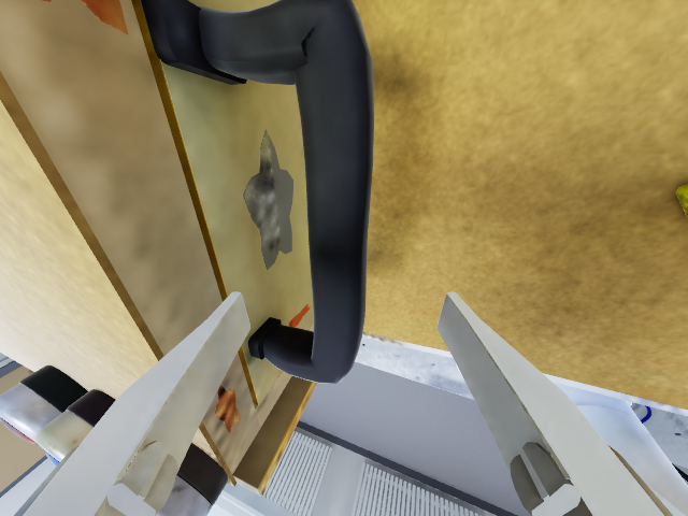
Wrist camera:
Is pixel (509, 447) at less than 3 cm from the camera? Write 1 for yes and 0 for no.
0
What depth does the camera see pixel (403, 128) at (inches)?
8.9
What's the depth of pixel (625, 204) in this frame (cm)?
19.7
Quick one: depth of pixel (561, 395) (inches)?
2.1
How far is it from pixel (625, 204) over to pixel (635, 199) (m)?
0.007
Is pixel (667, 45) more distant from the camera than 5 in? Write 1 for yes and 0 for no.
1
